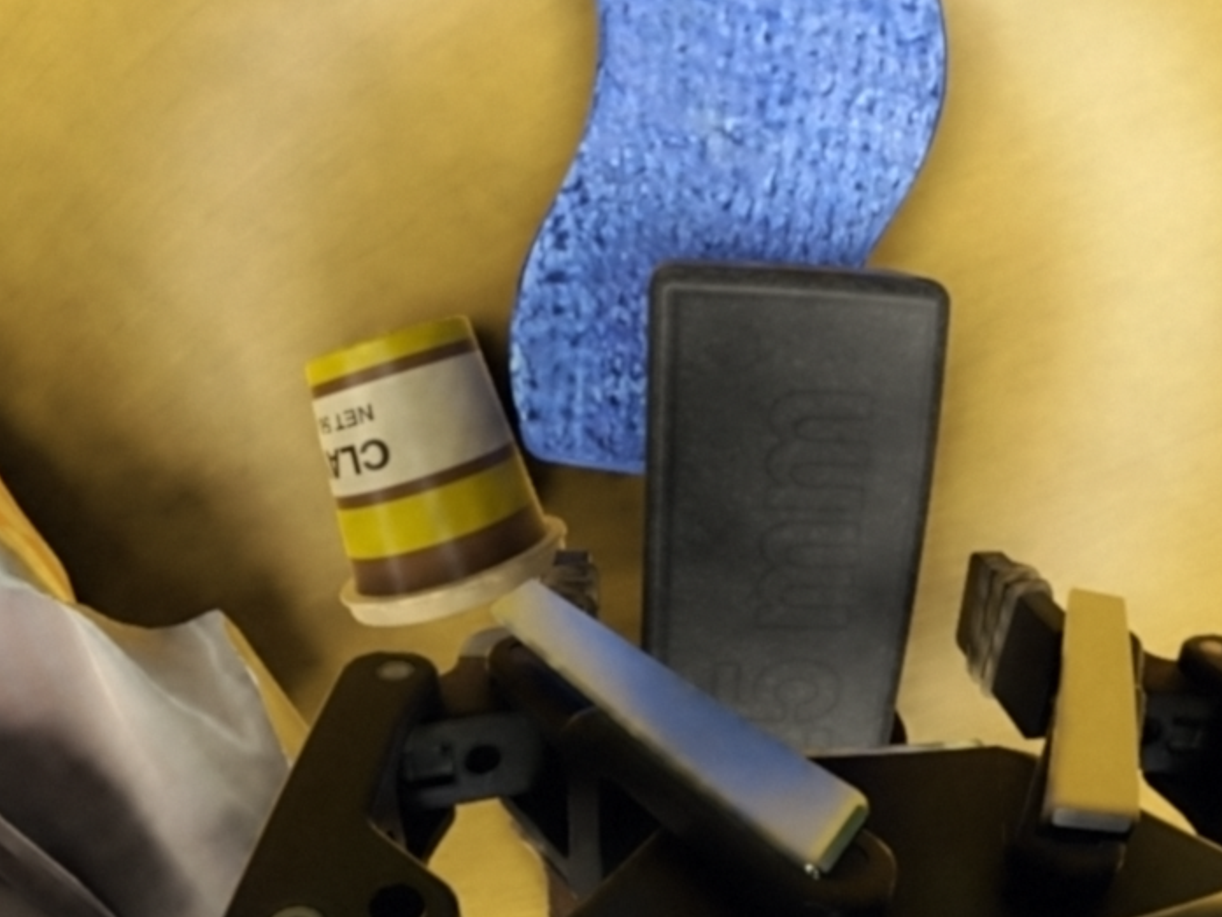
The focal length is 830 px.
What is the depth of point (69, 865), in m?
0.321
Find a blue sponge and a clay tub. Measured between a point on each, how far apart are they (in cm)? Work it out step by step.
Blue sponge: pixel (798, 130), depth ≈ 13.7 cm
Clay tub: pixel (419, 511), depth ≈ 15.6 cm
Difference across the image ≈ 9.9 cm
Depth difference = 15.6 − 13.7 = 1.9 cm
Total distance = √(difference across the image² + depth difference²) = √(9.9² + 1.9²) = 10.1 cm
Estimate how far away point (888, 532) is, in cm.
13.6
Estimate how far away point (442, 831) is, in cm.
11.2
